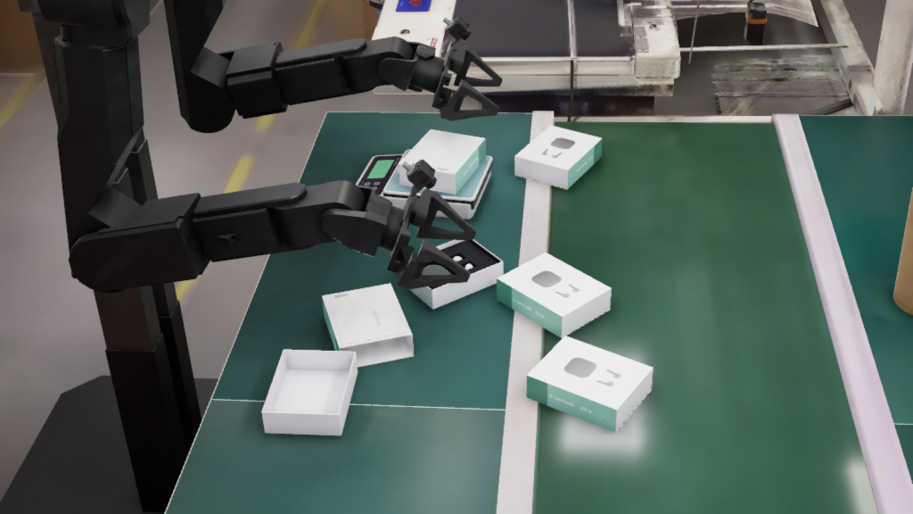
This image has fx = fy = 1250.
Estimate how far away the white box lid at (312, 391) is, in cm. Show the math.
Actual size ≈ 10.4 cm
Edge pixels: (268, 390), (352, 393)
Size in pixels = √((352 − 268)² + (393 − 390)²) = 84 px
Depth = focal length × actual size / size in pixels = 1250 × 10.4 / 84 = 154.8 cm
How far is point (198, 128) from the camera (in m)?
2.059
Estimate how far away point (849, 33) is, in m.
2.620
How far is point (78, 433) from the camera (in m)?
2.356
